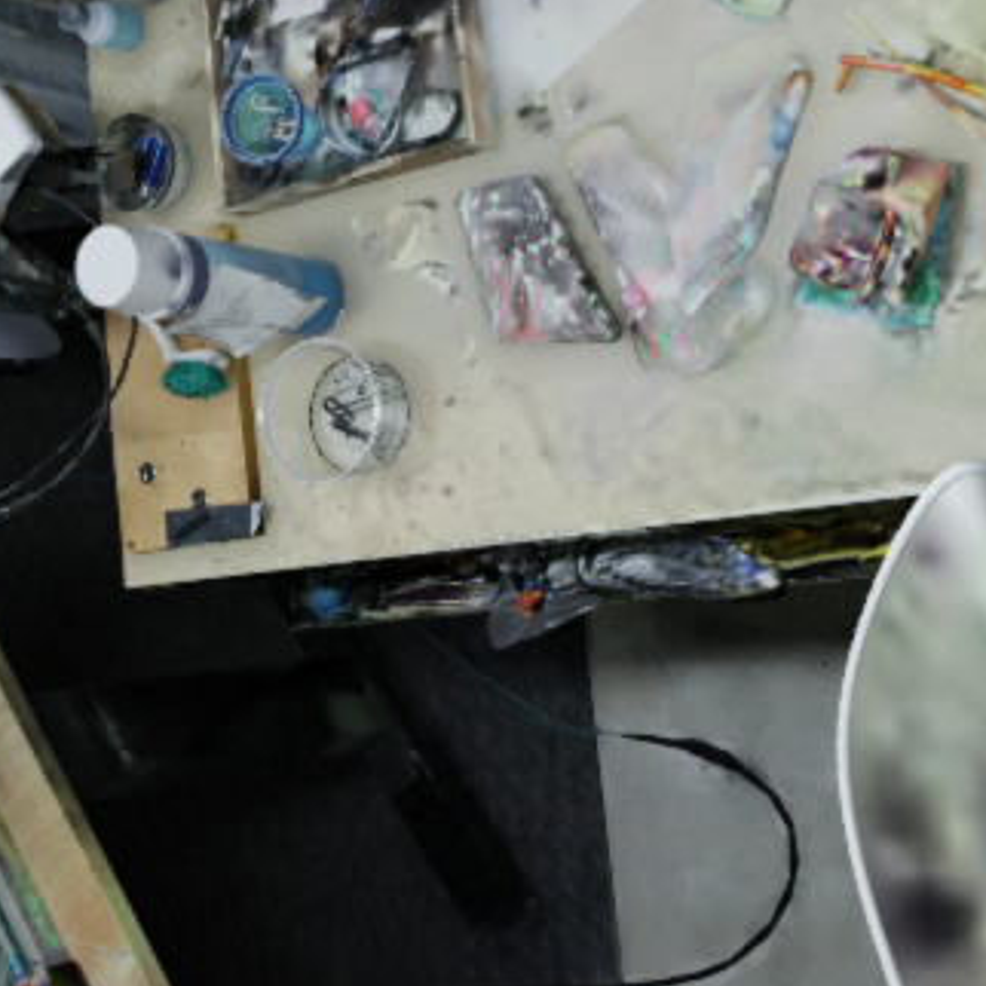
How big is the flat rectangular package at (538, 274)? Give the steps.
Real size ≈ 13.7 cm
Edge pixels: (506, 178), (561, 342)
Size in the image = √((561 − 506)² + (342 − 178)²) = 173 px
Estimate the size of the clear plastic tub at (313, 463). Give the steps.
Real size ≈ 12.2 cm
Edge pixels: (263, 385), (402, 449)
Size in the image = √((402 − 263)² + (449 − 385)²) = 153 px
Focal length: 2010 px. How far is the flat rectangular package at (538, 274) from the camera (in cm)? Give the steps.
Distance from the camera = focal length × real size / size in the image = 2010 × 13.7 / 173 = 159.2 cm
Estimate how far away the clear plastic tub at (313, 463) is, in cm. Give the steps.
Distance from the camera = focal length × real size / size in the image = 2010 × 12.2 / 153 = 160.3 cm
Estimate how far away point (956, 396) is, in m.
1.380
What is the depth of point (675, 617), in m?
2.484
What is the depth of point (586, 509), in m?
1.520
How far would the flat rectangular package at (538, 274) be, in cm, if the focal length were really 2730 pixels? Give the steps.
Distance from the camera = focal length × real size / size in the image = 2730 × 13.7 / 173 = 216.2 cm
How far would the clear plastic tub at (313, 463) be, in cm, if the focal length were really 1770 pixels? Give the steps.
Distance from the camera = focal length × real size / size in the image = 1770 × 12.2 / 153 = 141.1 cm
